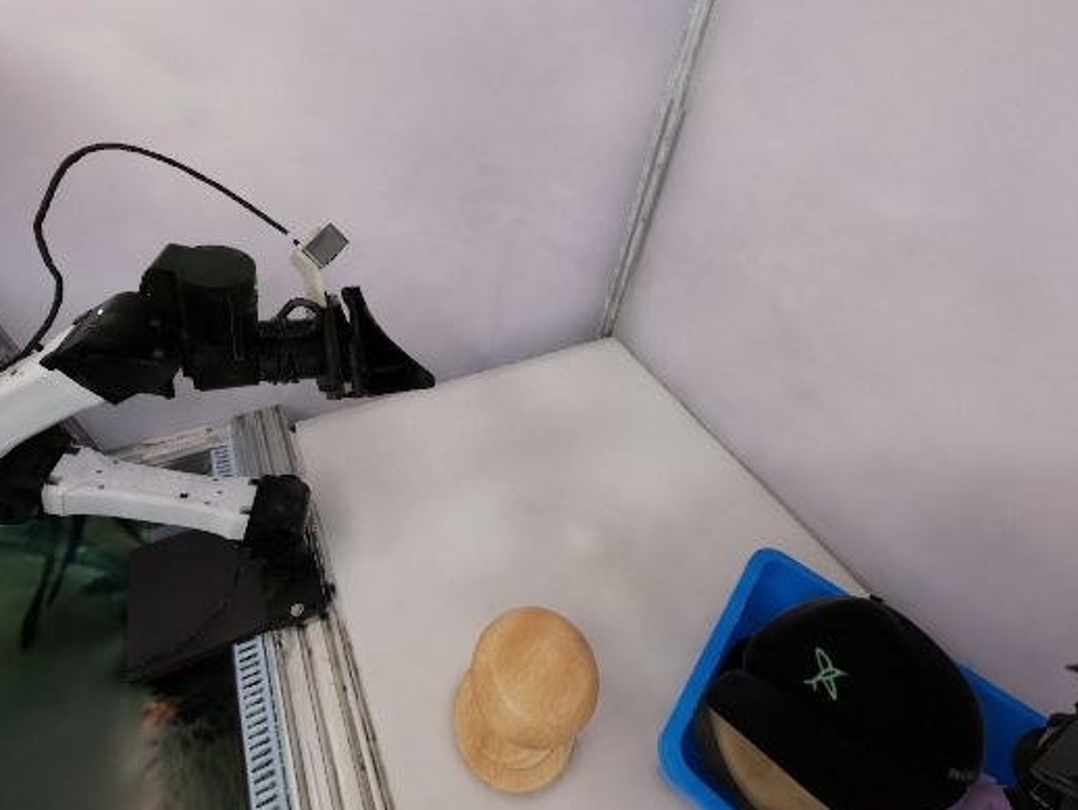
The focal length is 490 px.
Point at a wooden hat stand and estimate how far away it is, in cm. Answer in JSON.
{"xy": [533, 675], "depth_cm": 42.9}
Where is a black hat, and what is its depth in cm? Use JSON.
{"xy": [820, 661], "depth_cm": 47.2}
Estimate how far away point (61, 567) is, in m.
0.683
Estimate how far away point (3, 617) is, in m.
0.634
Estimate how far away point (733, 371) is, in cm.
87.9
